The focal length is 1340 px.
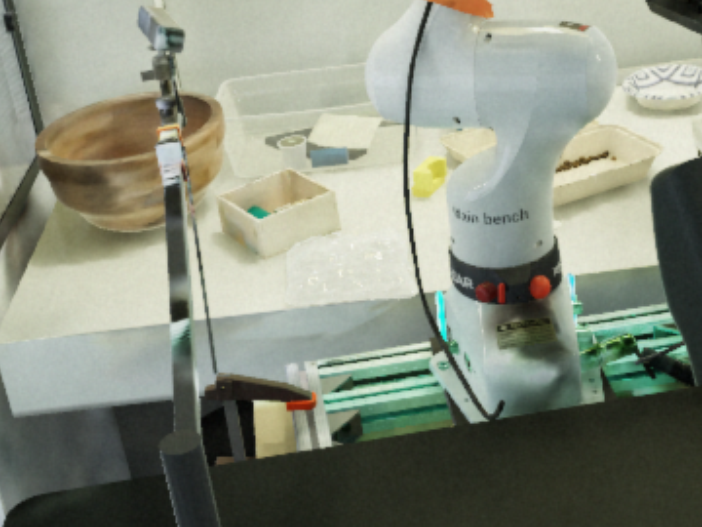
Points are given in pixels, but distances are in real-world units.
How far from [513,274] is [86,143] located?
101.0 cm

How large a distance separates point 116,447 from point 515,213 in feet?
4.761

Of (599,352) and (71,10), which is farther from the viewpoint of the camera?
(71,10)

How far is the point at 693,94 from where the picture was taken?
2174 mm

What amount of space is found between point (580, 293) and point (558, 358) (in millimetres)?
422

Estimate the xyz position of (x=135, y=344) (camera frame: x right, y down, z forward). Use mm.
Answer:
(-294, 111, 1821)

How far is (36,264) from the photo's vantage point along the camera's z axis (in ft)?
6.645

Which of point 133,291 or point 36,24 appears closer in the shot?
point 133,291

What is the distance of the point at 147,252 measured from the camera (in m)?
2.009

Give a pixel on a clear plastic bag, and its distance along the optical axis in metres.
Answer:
(334,264), 1.796 metres

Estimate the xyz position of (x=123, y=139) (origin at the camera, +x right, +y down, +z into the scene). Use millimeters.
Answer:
(-378, -206, 2213)

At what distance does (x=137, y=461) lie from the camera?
2697 millimetres

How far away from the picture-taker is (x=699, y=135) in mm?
1936

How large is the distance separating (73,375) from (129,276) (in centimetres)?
18.2

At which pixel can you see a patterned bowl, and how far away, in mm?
[681, 88], 2286 mm

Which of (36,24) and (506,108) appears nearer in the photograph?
(506,108)

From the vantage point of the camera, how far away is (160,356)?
72.05 inches

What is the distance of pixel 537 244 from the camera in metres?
1.411

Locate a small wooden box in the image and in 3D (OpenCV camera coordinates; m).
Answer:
[266,237], at (-0.122, -0.038, 1.920)

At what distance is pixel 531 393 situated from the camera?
138.3 cm
